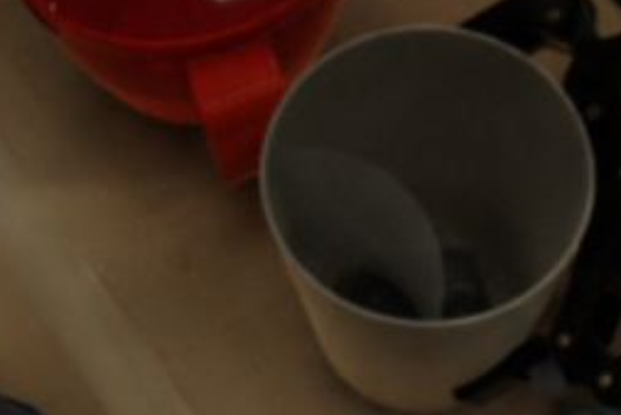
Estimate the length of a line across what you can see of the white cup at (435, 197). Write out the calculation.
True size: about 10.8 cm
Opposite edges: (364, 37), (506, 355)
Apparent size = sqrt((506 - 364)^2 + (355 - 37)^2) = 348 px
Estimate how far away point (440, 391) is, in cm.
38.3
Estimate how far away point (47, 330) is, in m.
0.446
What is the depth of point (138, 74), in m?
0.426
